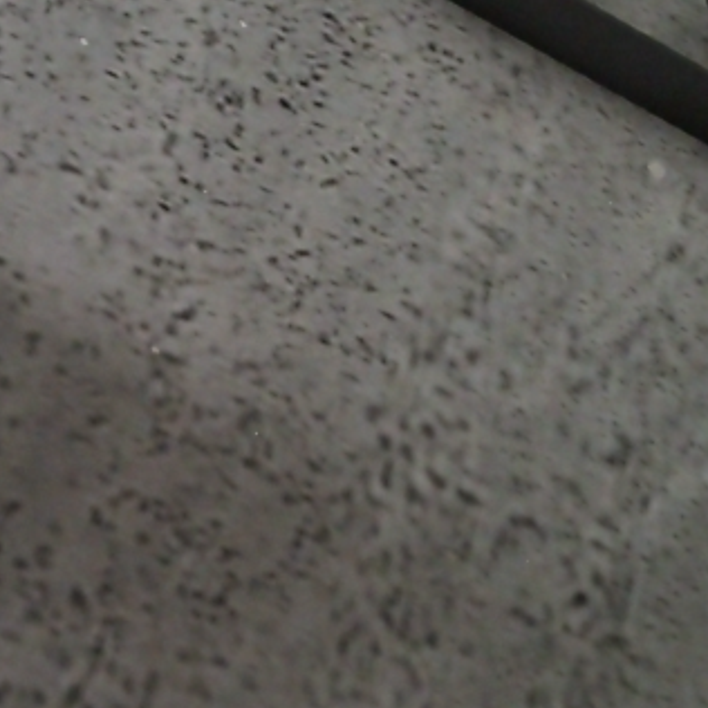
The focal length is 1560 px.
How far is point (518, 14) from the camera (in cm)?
32.1
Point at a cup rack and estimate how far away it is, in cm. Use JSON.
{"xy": [648, 72], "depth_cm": 32.2}
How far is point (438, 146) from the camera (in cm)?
30.1
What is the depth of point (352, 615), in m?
0.242
